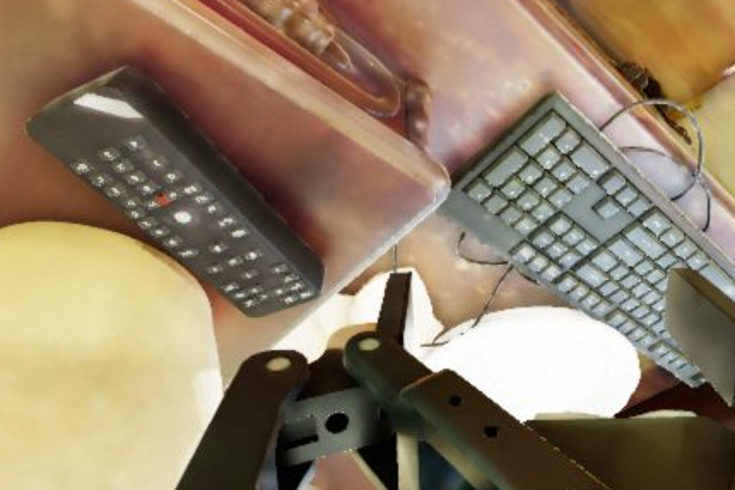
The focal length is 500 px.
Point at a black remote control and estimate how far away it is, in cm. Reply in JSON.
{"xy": [257, 270], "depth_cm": 28.1}
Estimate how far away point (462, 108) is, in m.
0.390
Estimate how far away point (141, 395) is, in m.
0.215
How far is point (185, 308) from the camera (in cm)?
28.3
